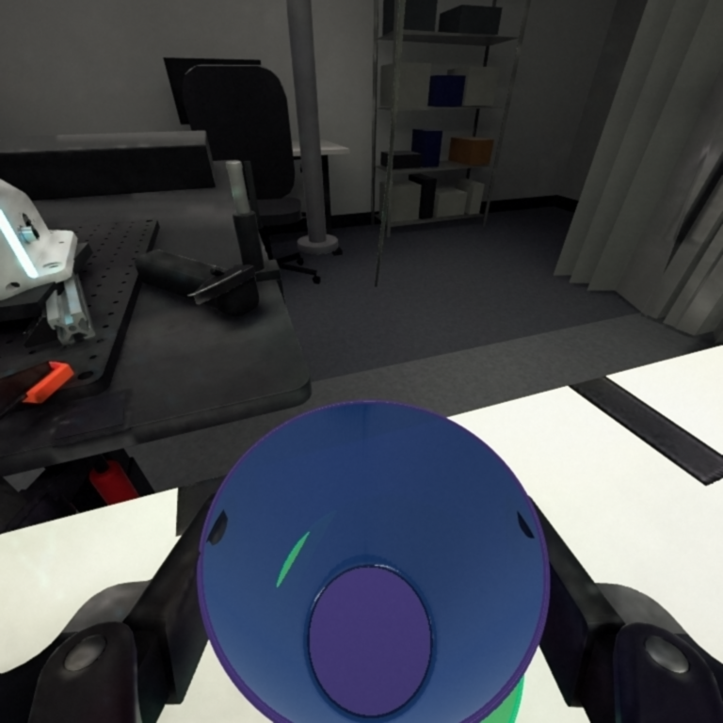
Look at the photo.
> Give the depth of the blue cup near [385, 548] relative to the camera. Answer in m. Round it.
Somewhere near 0.14 m.
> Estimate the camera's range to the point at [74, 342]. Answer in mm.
311 mm, roughly.
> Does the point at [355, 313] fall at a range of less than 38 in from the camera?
Nope
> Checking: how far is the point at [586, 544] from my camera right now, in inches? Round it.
8 in.
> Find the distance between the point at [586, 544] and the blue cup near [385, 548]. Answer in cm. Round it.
14 cm
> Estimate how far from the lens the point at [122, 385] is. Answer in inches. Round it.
Around 11 in.
